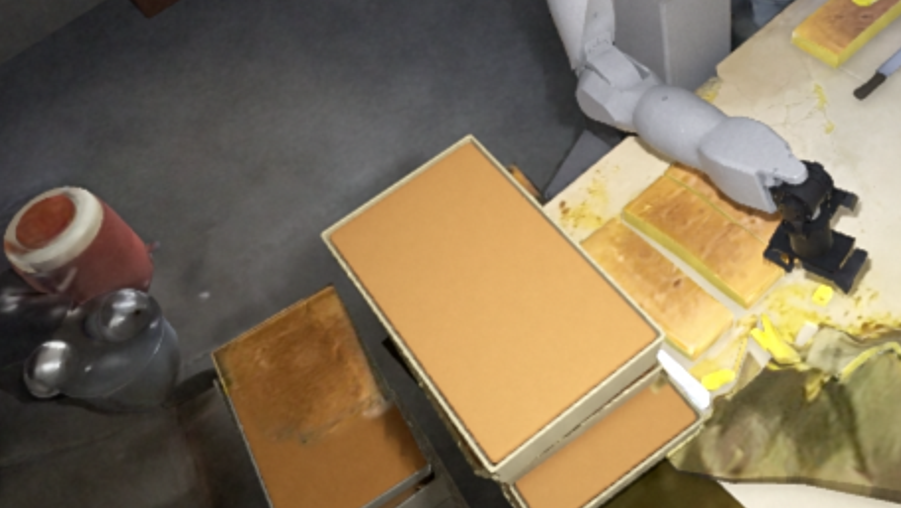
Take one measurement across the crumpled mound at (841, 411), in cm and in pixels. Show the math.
Physical size ≈ 24.1 cm
Edges: (837, 330), (845, 492)
Apparent size = √((845 - 837)² + (492 - 330)²) = 162 px
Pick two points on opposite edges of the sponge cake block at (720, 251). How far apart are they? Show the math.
Physical size ≈ 26.7 cm
Edges: (642, 193), (770, 288)
Apparent size = √((770 - 642)² + (288 - 193)²) = 159 px
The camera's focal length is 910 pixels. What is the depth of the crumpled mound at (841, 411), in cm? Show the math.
Depth = focal length · physical size / apparent size = 910 · 24.1 / 162 = 135.4 cm
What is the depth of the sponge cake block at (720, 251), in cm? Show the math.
Depth = focal length · physical size / apparent size = 910 · 26.7 / 159 = 152.8 cm
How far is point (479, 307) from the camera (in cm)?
121.4
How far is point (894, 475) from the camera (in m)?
1.201
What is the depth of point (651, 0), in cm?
163.7
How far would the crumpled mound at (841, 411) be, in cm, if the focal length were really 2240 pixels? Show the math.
Depth = focal length · physical size / apparent size = 2240 · 24.1 / 162 = 333.2 cm
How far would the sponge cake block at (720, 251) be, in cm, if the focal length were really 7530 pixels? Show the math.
Depth = focal length · physical size / apparent size = 7530 · 26.7 / 159 = 1264.5 cm
